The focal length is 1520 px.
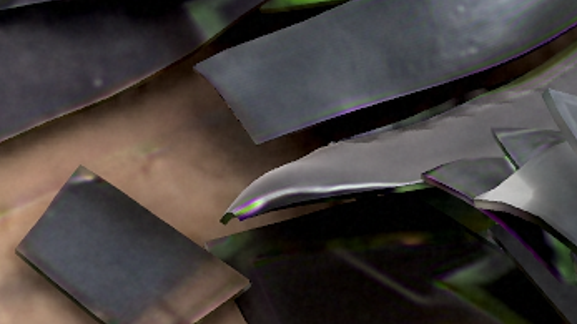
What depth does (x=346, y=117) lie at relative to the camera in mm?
343

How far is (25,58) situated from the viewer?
33.7 centimetres

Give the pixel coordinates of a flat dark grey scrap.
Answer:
[120, 243]

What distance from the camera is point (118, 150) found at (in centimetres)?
33.1

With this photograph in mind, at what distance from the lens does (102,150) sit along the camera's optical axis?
1.086 ft

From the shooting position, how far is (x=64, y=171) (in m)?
0.326

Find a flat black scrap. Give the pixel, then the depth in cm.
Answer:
(320, 318), 30.2 cm

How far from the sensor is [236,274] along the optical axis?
1.004 ft

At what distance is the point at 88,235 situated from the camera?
0.310 metres

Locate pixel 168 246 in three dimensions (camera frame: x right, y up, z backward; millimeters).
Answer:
(-24, -17, -309)

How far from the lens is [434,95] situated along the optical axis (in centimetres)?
35.0

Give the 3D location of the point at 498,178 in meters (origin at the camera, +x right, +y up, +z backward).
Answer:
(0.038, -0.003, -0.280)
